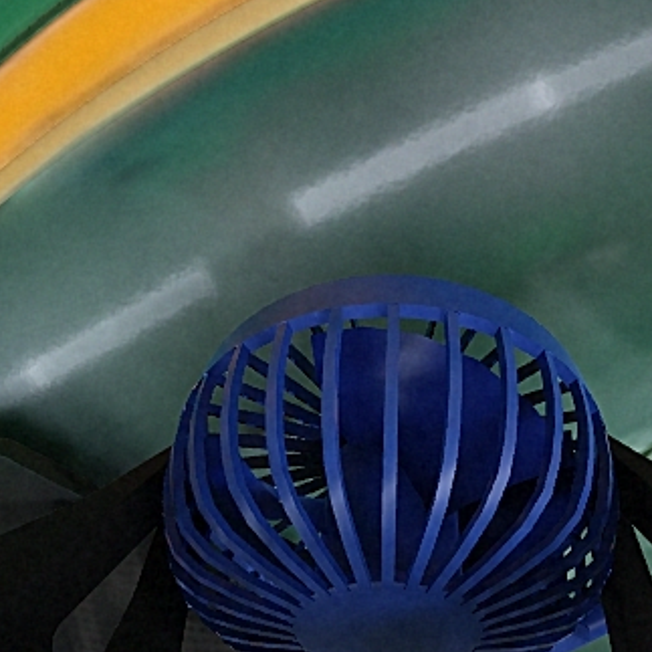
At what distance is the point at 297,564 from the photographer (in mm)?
73

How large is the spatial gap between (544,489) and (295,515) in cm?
3.2

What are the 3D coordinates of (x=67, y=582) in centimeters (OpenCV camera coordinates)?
(-3.7, 3.6, 6.8)

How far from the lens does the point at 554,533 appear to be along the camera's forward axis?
7.0 cm

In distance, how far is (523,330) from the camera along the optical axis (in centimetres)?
8.7

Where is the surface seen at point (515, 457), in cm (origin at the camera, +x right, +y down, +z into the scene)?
(2.9, 2.1, 8.2)

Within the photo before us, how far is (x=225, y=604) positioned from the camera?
3.26 inches

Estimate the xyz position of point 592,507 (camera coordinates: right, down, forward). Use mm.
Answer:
(53, 38, 102)

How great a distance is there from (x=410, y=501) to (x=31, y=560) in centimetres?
5.9

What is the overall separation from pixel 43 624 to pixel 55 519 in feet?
0.061

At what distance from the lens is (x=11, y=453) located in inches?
6.63

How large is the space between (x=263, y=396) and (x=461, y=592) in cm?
5.6

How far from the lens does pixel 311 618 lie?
0.255ft

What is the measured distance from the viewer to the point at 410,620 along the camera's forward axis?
75mm

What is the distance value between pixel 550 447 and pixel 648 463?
0.097 ft

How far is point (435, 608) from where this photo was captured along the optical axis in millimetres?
73

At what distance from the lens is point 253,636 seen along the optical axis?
87 millimetres

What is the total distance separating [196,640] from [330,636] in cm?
12.5
